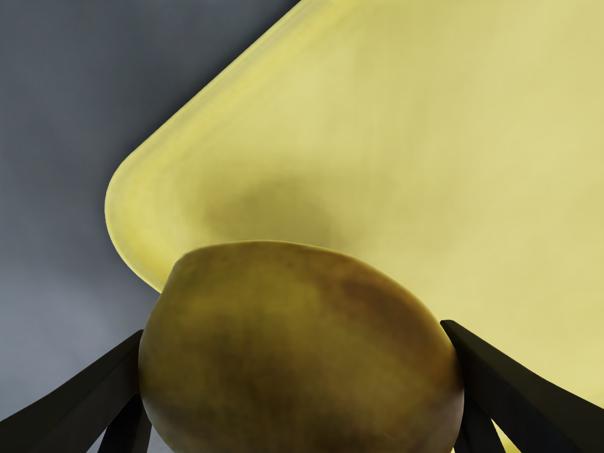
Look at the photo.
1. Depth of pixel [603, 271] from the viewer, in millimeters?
167
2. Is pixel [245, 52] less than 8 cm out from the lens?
No
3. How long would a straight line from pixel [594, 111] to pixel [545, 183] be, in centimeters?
2.5
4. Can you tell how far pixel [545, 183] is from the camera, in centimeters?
14.8
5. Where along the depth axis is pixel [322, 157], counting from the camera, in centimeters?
14.7
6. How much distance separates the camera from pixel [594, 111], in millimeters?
134
